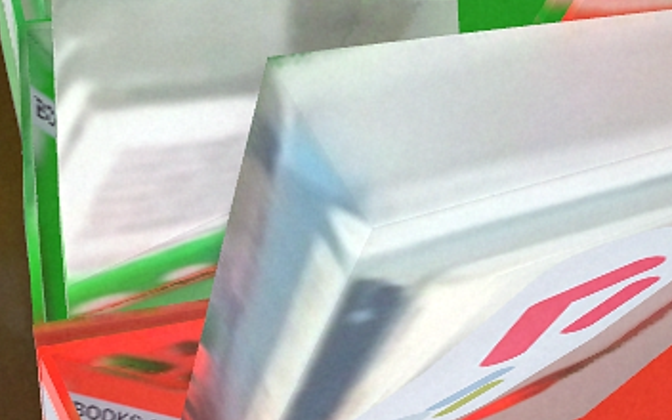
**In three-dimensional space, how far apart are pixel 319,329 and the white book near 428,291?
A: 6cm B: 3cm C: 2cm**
C

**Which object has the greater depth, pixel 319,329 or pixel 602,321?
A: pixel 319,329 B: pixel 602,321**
B

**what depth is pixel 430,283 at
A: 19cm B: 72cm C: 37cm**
A

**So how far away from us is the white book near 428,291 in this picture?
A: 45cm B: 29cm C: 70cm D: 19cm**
D

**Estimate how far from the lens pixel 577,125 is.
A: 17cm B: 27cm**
A

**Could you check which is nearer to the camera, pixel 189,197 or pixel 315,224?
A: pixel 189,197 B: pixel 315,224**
B

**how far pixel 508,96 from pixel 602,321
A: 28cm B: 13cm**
B

